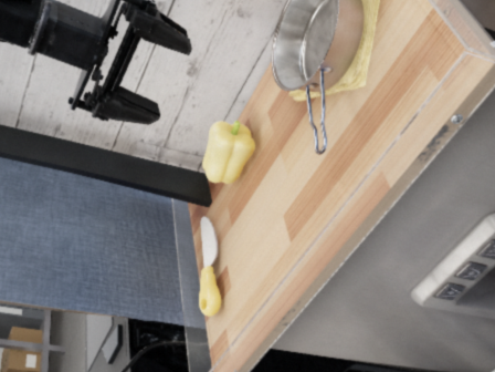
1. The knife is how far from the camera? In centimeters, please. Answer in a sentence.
Measured from the camera, the knife is 63.0cm away.
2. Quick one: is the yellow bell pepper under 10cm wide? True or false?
true
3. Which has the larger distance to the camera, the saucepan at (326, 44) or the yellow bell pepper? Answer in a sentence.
Of the pair the saucepan at (326, 44) and the yellow bell pepper, the one farther out is the yellow bell pepper.
